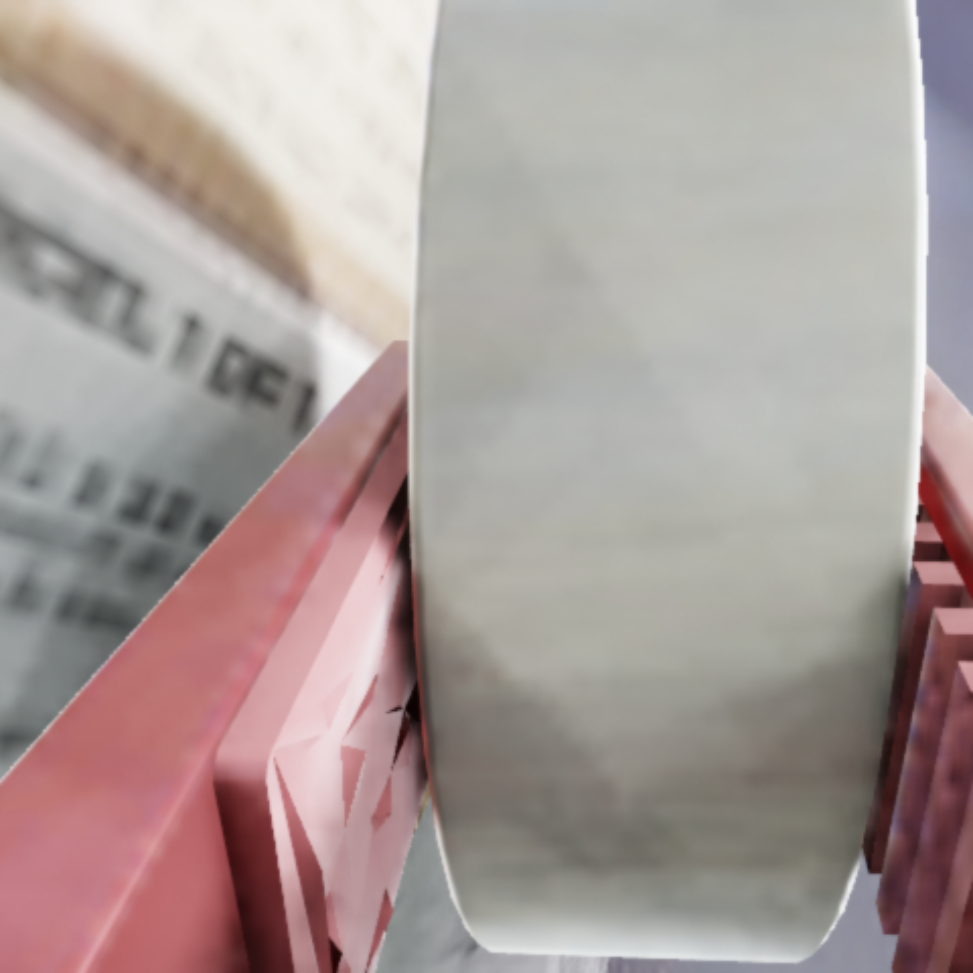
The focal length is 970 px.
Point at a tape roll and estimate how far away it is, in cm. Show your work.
Location: (621, 187)
Opposite edges: (409, 481), (918, 481)
Apparent size = 918 − 409 = 509 px
True size ≈ 2.5 cm
Distance from the camera = focal length × true size ÷ apparent size = 970 × 2.5 ÷ 509 = 4.8 cm
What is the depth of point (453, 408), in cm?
4.9
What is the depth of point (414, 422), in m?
0.049
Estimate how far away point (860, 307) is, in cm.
4.8
